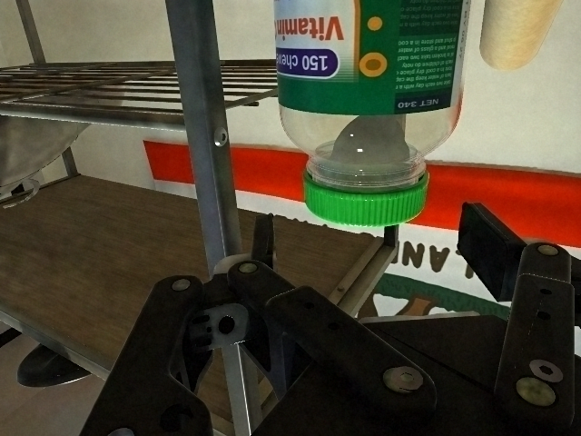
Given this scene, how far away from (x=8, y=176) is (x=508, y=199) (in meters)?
0.801

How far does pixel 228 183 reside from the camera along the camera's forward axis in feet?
0.625

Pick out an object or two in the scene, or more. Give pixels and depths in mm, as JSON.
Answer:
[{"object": "shoe rack", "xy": [71, 297], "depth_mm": 420}]

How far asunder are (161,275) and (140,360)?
14.89 inches

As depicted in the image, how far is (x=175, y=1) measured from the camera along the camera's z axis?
0.511 ft

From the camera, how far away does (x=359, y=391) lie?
7.4 cm

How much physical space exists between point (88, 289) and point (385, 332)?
0.412 metres

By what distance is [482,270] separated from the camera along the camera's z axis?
14.7cm

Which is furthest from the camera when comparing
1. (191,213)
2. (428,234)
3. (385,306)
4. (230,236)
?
(385,306)

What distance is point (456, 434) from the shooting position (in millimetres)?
69

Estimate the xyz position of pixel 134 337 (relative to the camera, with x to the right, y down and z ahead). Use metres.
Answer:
(-0.035, 0.027, 0.094)

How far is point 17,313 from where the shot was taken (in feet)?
1.298

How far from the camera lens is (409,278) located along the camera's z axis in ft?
3.209

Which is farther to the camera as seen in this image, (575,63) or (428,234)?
(428,234)

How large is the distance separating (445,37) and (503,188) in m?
0.748

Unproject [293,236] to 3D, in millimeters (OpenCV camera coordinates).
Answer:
(4, 23, 512)

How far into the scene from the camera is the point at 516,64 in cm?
32.1

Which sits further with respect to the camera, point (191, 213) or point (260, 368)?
point (191, 213)
